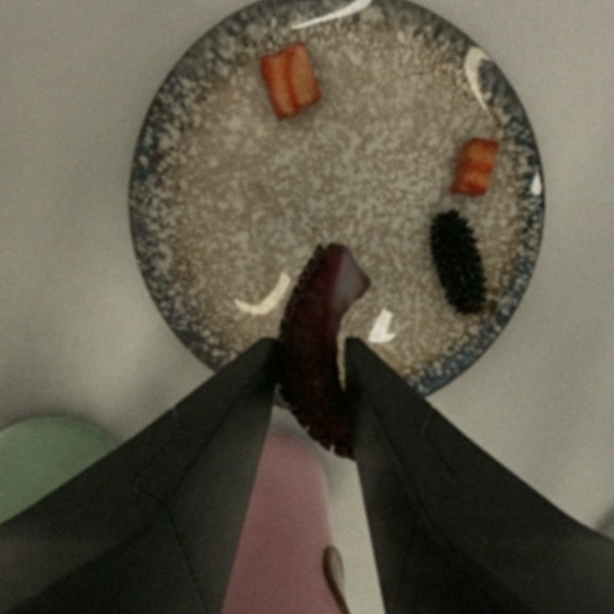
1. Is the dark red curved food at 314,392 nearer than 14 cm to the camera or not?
Yep.
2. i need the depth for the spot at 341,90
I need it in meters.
The spot at 341,90 sits about 0.182 m away.
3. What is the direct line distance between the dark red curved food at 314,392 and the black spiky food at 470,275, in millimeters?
It comes to 158 mm.
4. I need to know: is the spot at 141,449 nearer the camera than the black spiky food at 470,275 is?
Yep.
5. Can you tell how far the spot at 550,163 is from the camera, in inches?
8.2 in.
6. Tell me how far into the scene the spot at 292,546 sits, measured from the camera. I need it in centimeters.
About 14.2 cm from the camera.
